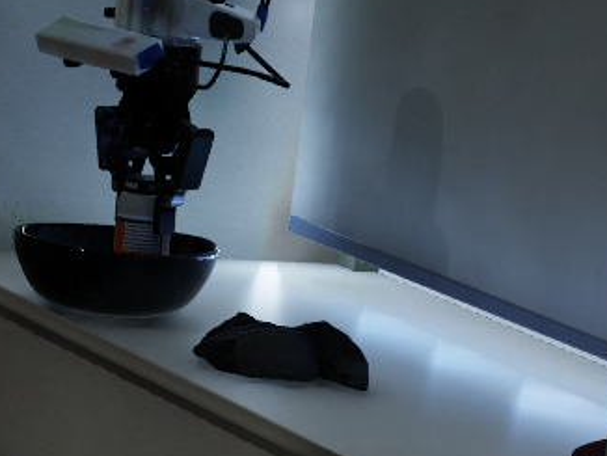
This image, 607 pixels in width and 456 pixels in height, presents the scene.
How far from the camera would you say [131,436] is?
3702mm

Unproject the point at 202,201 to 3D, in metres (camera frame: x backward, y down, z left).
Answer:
(-4.222, -0.026, 0.101)

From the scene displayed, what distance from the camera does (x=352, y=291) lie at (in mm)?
4146

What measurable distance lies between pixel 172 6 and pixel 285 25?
1.515 feet

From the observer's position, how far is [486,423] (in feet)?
11.63

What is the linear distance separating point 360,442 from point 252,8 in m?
0.90

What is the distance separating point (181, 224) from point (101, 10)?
0.24 metres

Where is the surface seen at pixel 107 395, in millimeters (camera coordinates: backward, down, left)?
(-3748, 148, 173)

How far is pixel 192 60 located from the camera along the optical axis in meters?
3.80

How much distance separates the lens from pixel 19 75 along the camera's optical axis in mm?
4105

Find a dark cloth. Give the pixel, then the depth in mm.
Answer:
[341,363], 3620 mm

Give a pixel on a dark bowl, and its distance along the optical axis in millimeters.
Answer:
(56, 261), 3777 millimeters

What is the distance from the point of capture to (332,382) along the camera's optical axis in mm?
3643

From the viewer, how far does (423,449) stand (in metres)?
3.40

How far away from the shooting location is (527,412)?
362.0 cm
